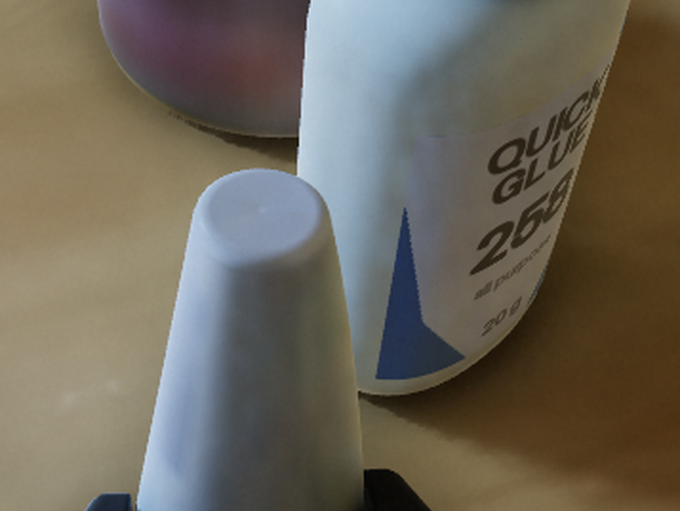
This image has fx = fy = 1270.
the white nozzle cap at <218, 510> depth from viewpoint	9.8 cm
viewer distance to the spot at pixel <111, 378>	14.2 cm
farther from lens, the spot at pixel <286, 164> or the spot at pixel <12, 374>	the spot at pixel <286, 164>
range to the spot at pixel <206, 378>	8.9 cm
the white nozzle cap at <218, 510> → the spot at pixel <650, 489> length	5.8 cm
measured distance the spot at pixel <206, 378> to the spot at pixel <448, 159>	3.3 cm
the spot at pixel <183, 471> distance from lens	9.7 cm
